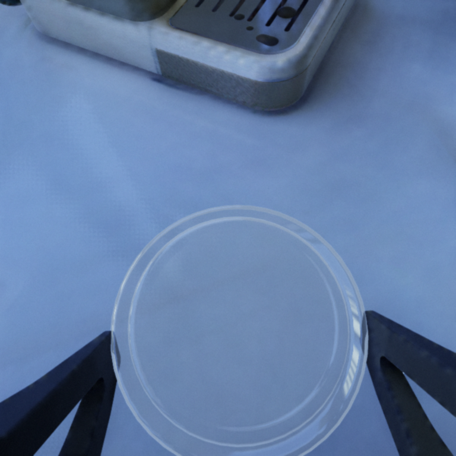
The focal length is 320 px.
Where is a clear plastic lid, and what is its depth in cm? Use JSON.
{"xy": [219, 324], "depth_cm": 10.5}
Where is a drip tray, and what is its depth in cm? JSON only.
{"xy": [207, 19], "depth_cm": 22.8}
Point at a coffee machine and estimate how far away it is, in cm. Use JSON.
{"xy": [253, 72], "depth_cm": 21.4}
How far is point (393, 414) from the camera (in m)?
0.09
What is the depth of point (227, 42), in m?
0.22
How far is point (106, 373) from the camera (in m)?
0.10
